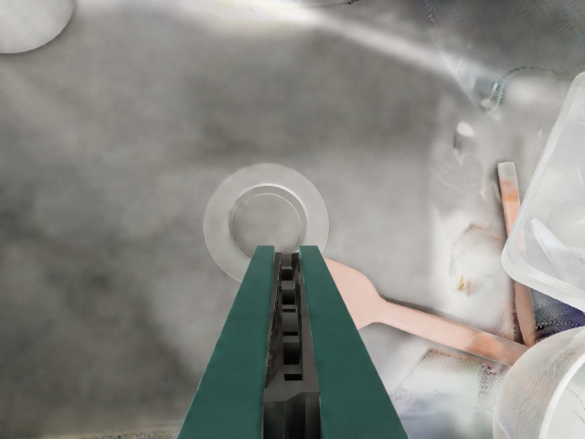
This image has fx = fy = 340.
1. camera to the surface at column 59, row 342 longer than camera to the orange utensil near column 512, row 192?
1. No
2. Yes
1
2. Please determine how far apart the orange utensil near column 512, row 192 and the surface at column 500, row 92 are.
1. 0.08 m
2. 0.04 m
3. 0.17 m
1
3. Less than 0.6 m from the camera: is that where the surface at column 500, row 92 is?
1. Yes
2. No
1
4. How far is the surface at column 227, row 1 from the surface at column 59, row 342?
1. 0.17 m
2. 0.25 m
2
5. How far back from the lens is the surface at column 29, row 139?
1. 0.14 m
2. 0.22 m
2
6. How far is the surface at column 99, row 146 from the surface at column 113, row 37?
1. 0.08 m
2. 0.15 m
1
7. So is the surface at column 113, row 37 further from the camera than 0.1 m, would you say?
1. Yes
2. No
1
